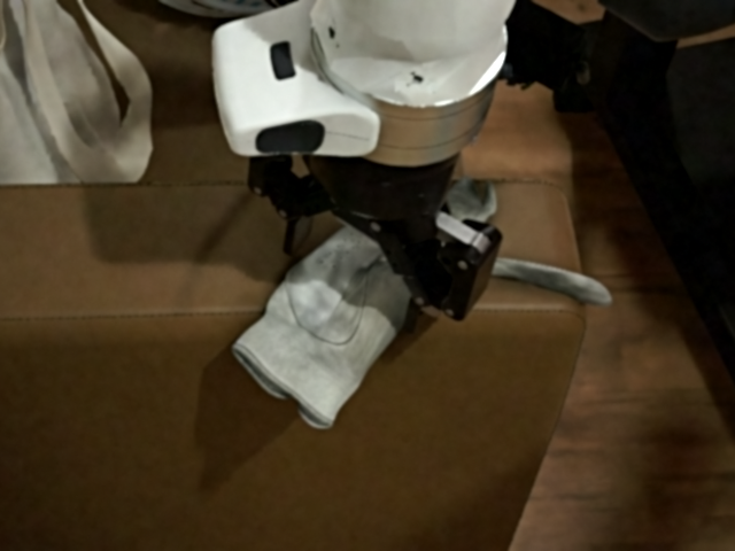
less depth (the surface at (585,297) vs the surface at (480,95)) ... the surface at (480,95)
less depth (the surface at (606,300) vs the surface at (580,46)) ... the surface at (580,46)
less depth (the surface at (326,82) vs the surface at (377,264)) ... the surface at (326,82)
